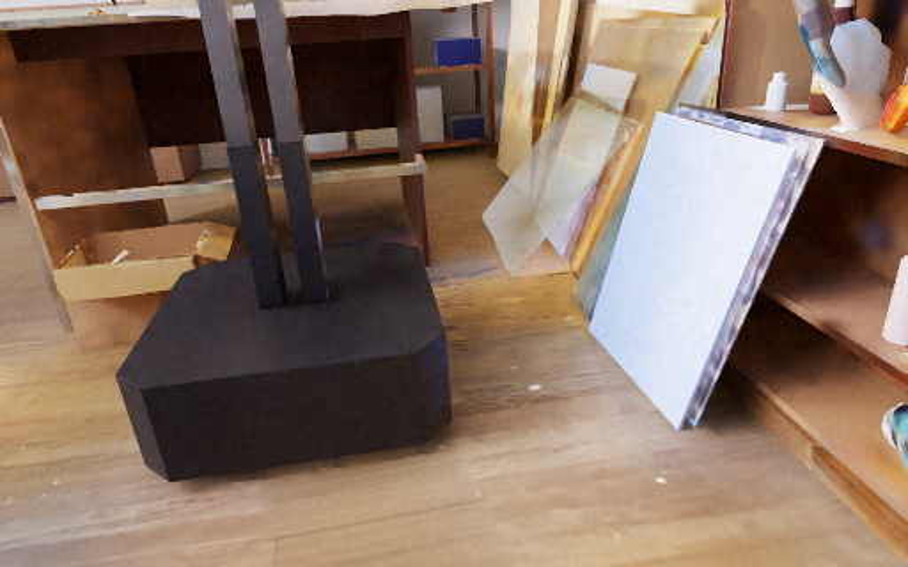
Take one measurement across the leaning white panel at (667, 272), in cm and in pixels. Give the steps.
Physical size ≈ 56.9 cm
Edge pixels: (626, 371), (727, 131)
Size in pixels = sqrt((727 - 626)^2 + (371 - 131)^2) = 260 px
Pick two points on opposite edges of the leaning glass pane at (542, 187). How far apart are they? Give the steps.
Physical size ≈ 60.3 cm
Edge pixels: (495, 246), (604, 110)
Size in pixels = sqrt((604 - 495)^2 + (246 - 110)^2) = 174 px
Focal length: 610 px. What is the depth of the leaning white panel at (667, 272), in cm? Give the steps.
Depth = focal length * physical size / size in pixels = 610 * 56.9 / 260 = 133.5 cm
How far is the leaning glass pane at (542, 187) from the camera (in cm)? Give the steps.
Depth = focal length * physical size / size in pixels = 610 * 60.3 / 174 = 211.4 cm
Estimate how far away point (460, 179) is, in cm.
319.8
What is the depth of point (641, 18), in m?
1.997
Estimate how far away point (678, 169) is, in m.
1.325
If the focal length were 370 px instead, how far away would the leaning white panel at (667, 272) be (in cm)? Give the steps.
Depth = focal length * physical size / size in pixels = 370 * 56.9 / 260 = 81.0 cm
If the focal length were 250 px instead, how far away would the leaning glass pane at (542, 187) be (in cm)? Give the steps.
Depth = focal length * physical size / size in pixels = 250 * 60.3 / 174 = 86.6 cm
